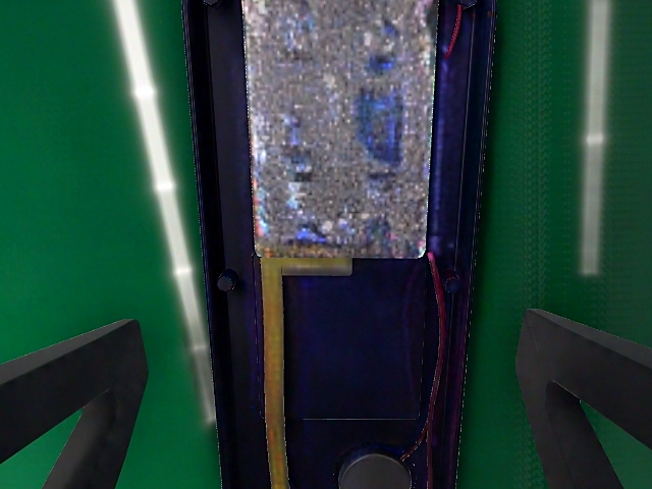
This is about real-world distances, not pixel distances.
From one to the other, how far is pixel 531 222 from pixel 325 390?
0.193ft

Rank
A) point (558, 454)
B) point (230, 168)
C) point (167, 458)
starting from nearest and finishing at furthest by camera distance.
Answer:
point (558, 454)
point (230, 168)
point (167, 458)

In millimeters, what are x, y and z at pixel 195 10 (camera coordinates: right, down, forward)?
(-24, -42, 93)

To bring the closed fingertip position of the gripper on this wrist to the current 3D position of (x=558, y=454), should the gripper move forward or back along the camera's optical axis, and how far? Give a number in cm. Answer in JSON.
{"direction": "back", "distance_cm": 2.0}

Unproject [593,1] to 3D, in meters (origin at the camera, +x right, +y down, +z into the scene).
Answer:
(0.051, -0.046, 0.096)

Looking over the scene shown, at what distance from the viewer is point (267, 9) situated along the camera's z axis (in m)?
0.090

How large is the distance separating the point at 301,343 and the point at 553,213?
0.062m

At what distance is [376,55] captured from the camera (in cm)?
9.2

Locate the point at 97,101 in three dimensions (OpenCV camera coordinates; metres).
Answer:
(-0.046, -0.029, 0.105)

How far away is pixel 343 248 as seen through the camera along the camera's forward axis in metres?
0.103

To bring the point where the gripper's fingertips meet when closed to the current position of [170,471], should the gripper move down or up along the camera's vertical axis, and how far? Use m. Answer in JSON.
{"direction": "down", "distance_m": 0.039}

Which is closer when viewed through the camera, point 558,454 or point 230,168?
point 558,454

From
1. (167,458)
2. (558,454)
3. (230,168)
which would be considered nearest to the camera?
(558,454)

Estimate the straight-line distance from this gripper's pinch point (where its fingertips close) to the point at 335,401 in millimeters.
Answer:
22

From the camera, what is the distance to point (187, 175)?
109 millimetres

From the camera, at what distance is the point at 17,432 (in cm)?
6.6

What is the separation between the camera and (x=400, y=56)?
0.092m

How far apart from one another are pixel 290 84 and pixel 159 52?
2.9 centimetres

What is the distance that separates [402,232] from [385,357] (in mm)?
30

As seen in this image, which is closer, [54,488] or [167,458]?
[54,488]

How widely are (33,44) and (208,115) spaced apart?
0.124ft

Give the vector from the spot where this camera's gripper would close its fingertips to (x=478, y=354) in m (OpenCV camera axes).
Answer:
(0.035, 0.006, 0.017)

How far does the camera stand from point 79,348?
8.0 centimetres

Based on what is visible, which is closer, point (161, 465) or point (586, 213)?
point (586, 213)

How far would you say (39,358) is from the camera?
75mm

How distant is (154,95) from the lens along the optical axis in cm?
10.4

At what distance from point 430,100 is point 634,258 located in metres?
0.060
